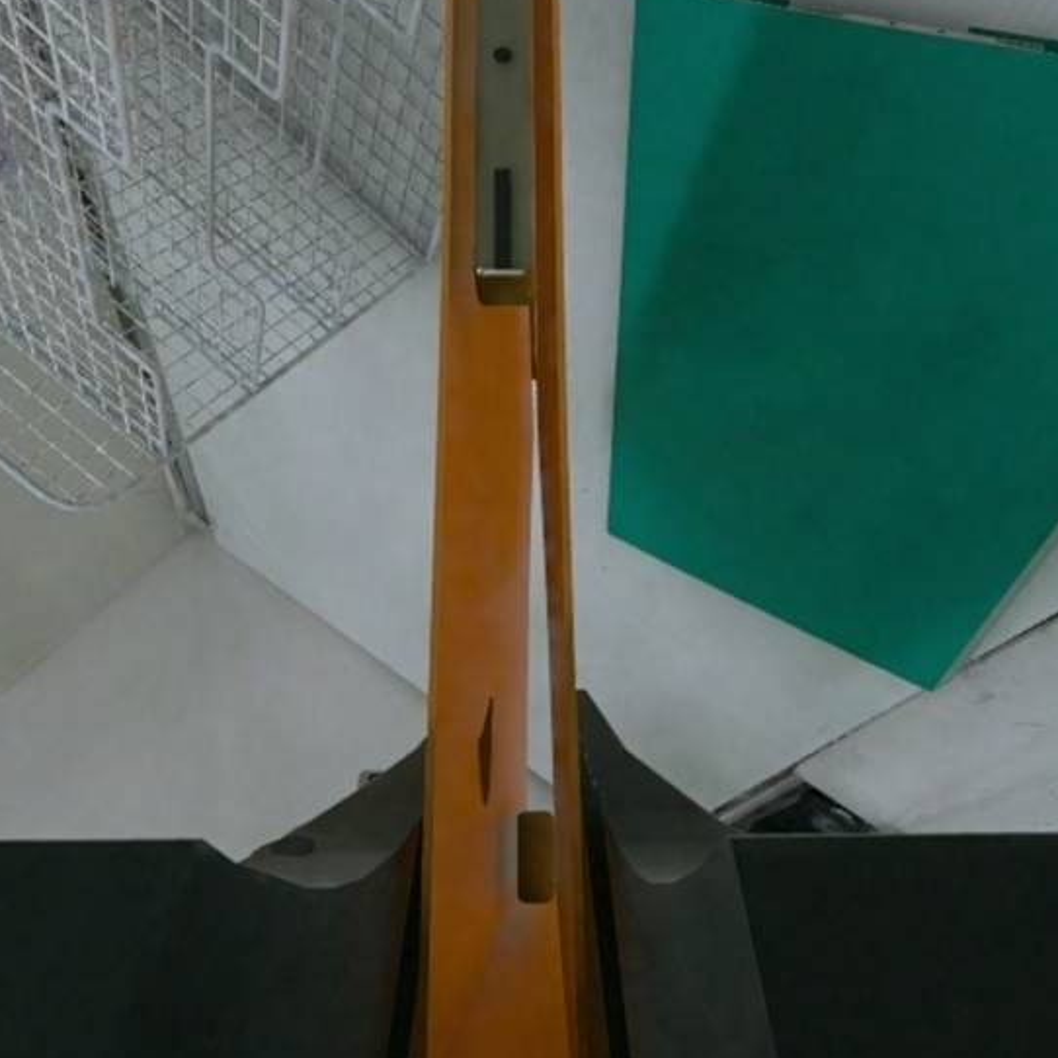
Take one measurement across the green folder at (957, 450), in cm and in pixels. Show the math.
Physical size ≈ 31.4 cm
Opposite edges: (921, 688), (1022, 33)
Apparent size = √((1022 − 921)² + (688 − 33)²) = 663 px
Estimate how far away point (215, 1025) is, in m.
0.035
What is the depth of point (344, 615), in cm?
95.7
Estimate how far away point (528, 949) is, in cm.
16.0
